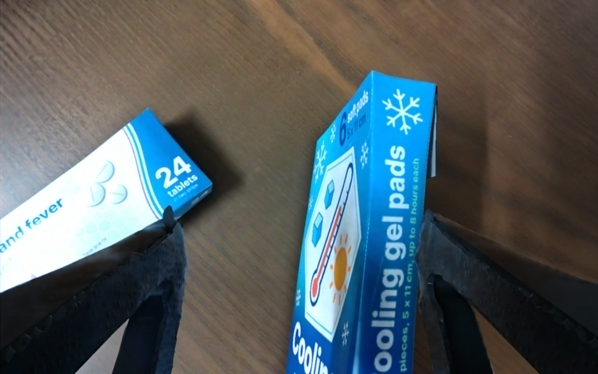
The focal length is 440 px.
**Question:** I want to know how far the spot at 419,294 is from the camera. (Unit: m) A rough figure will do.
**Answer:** The spot at 419,294 sits about 0.25m away.

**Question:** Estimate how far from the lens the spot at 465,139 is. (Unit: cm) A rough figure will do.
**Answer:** Looks like 26cm.

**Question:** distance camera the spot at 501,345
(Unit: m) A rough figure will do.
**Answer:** Estimated at 0.25m.

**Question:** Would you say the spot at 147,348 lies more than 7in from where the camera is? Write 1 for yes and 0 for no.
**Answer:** 0

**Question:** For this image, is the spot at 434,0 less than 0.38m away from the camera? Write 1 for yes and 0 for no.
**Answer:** 1

